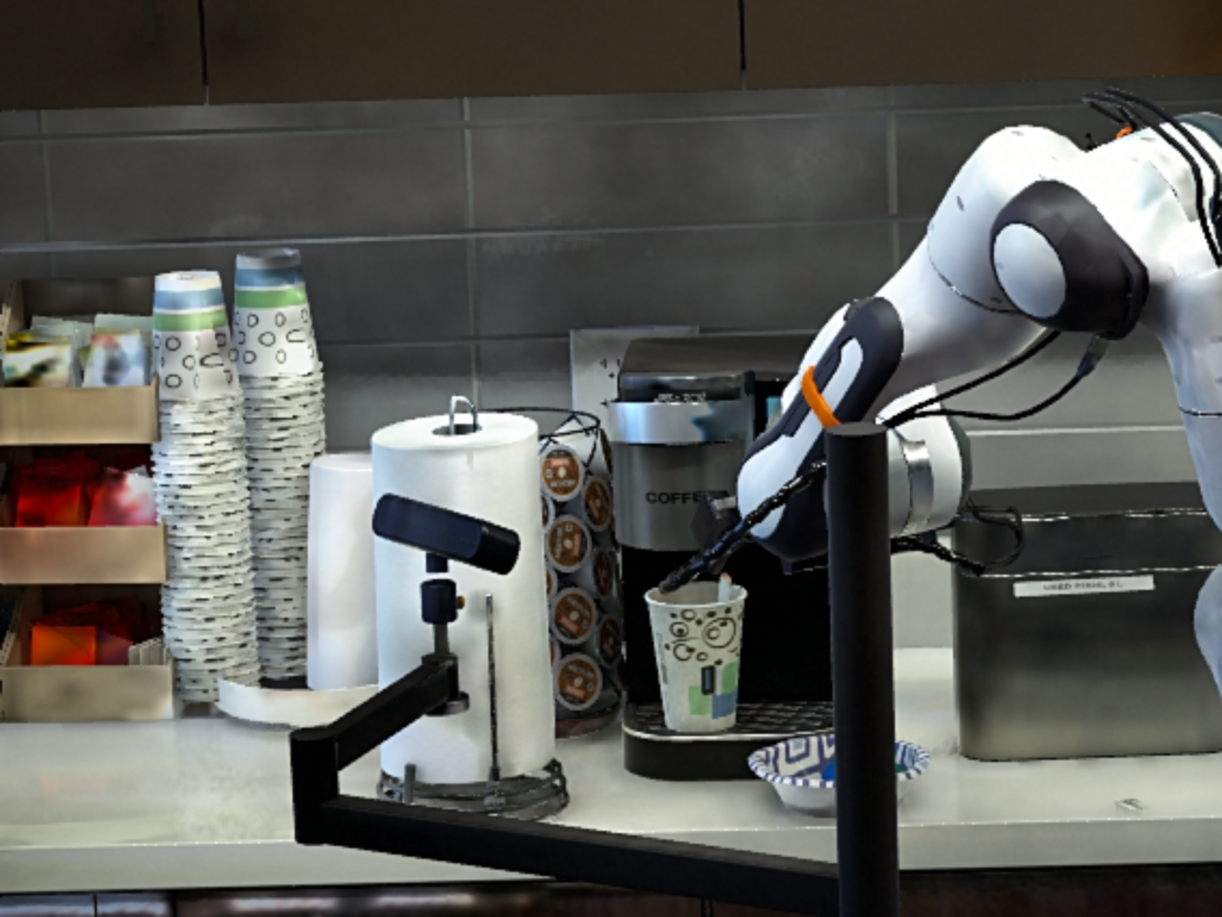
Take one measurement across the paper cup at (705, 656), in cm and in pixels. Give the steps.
True span ≈ 7.1 cm
Edge pixels: (656, 656), (739, 656)
Apparent span = 739 - 656 = 83 px
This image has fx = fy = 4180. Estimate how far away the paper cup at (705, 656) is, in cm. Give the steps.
Distance from the camera = focal length · true span / apparent span = 4180 · 7.1 / 83 = 357.6 cm
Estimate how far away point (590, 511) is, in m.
3.731
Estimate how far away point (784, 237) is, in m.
3.983
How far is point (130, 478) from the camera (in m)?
3.852
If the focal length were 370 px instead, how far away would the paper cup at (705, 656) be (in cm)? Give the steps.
Distance from the camera = focal length · true span / apparent span = 370 · 7.1 / 83 = 31.7 cm
